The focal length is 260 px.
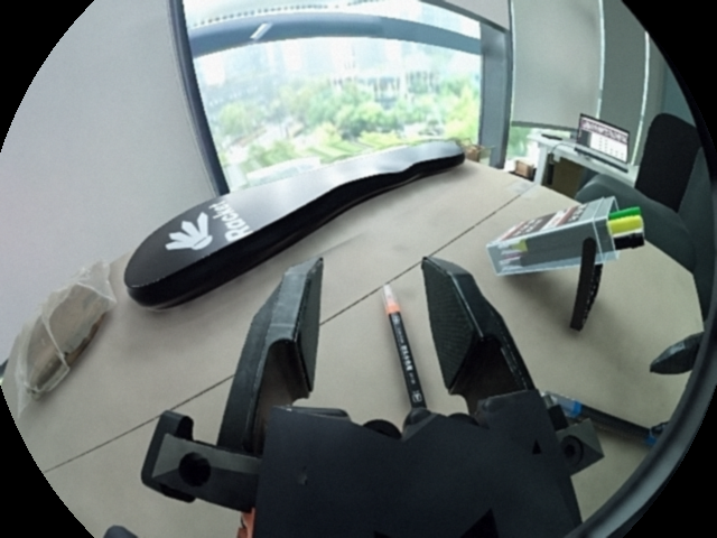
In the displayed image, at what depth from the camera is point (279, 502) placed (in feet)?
0.055

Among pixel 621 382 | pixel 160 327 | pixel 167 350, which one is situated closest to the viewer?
pixel 621 382

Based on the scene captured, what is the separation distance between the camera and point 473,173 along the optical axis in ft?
1.554

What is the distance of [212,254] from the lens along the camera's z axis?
0.239 meters

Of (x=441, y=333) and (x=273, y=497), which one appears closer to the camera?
(x=273, y=497)

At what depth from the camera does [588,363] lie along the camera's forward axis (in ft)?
0.496

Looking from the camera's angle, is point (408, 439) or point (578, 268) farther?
point (578, 268)

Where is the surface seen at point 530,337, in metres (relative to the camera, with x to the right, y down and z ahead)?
(0.148, 0.059, 0.184)

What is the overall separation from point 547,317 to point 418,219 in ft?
0.684

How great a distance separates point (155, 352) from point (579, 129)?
1815 mm

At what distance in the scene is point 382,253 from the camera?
29.0 centimetres

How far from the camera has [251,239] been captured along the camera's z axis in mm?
265

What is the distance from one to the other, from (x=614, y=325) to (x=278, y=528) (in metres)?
0.315

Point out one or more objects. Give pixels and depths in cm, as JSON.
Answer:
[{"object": "black racket bag", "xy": [231, 228], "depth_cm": 27.7}, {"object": "brown package", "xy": [73, 308], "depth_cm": 18.0}, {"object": "orange-capped pen", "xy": [411, 378], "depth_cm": 16.3}, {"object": "laptop", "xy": [605, 142], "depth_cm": 82.4}]

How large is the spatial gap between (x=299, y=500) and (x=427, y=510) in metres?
0.012

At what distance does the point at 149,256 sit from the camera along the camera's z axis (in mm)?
260

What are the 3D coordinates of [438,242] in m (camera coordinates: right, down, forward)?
(0.095, -0.031, 0.298)

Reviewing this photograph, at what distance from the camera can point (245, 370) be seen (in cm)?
5.3
